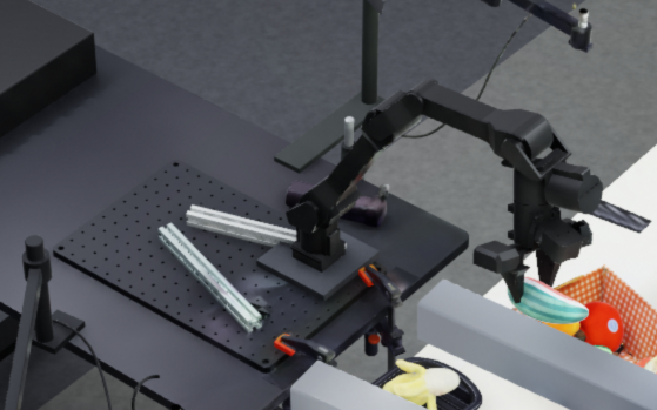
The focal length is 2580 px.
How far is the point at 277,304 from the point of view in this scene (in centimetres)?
405.2

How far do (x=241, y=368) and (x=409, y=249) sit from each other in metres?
0.387

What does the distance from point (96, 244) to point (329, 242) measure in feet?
1.280

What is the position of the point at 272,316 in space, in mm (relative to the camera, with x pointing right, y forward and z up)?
(-88, 4030, -175)

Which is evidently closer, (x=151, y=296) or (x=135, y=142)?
(x=151, y=296)

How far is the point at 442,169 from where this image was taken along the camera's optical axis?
5.627 metres

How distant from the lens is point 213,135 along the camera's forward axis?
14.471 feet

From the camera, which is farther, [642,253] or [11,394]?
[642,253]

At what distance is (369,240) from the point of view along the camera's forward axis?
4193mm

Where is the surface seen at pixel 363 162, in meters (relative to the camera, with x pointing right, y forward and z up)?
(0.053, 3.895, 0.064)

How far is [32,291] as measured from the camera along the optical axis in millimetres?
3844

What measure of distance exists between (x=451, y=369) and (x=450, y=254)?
0.964 feet

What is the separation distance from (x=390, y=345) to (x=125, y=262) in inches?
17.59

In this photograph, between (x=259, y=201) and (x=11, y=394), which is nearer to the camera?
(x=11, y=394)

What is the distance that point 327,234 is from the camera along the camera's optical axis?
4.058m

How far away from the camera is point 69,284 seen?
4110 millimetres

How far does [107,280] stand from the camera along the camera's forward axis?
4.099 metres
